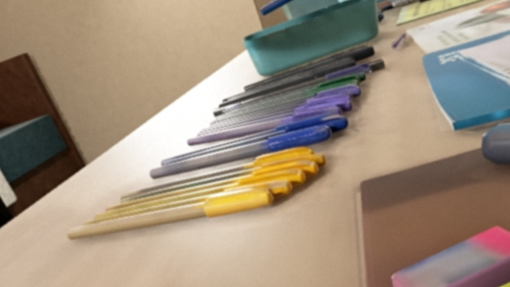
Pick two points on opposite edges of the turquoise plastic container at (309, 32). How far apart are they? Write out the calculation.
Actual size ≈ 16.6 cm
Edges: (250, 58), (377, 14)
Apparent size = √((377 - 250)² + (58 - 14)²) = 134 px
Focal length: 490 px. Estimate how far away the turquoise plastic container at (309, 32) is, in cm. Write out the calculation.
Depth = focal length × actual size / apparent size = 490 × 16.6 / 134 = 60.7 cm
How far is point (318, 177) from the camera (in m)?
0.266
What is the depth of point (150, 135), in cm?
53.3
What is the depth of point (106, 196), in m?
0.368
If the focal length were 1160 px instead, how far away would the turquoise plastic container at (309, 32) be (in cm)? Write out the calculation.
Depth = focal length × actual size / apparent size = 1160 × 16.6 / 134 = 143.7 cm
